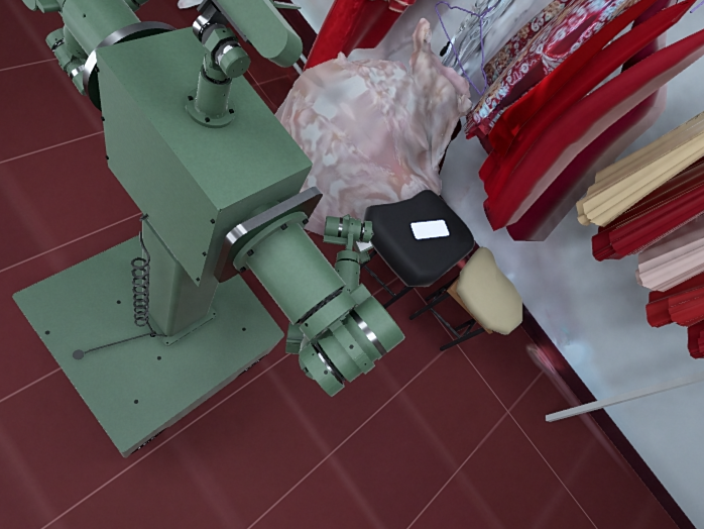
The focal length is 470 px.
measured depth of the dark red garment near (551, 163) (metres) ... 1.46
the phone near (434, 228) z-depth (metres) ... 1.80
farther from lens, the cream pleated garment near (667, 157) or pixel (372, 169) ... pixel (372, 169)
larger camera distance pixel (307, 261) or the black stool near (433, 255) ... black stool near (433, 255)
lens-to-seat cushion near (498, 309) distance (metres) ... 1.78
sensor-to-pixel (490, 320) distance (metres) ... 1.76
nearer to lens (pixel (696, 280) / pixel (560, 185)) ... pixel (696, 280)
